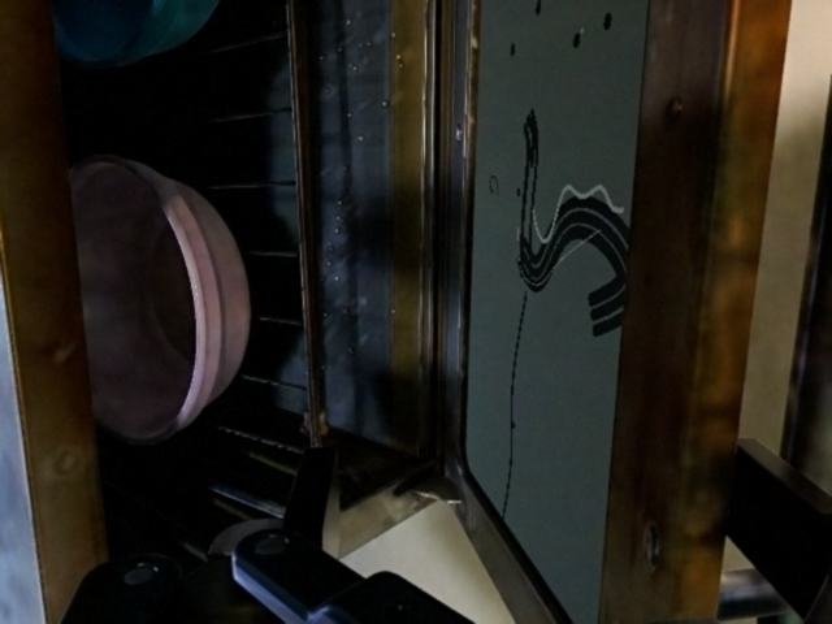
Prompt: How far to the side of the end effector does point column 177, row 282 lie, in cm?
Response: 12.5 cm to the left

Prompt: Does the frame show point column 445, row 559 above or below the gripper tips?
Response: below

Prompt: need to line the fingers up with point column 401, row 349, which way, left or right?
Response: left

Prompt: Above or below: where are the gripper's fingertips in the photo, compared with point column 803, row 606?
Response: above

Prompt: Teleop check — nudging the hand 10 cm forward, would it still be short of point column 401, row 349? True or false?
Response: true

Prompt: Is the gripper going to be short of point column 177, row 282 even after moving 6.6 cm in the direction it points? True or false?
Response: true

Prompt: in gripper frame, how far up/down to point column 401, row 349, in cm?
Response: 1.8 cm down

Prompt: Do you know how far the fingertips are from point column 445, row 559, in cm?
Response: roughly 30.4 cm

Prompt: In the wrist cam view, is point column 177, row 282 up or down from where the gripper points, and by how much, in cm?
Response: 1.9 cm up

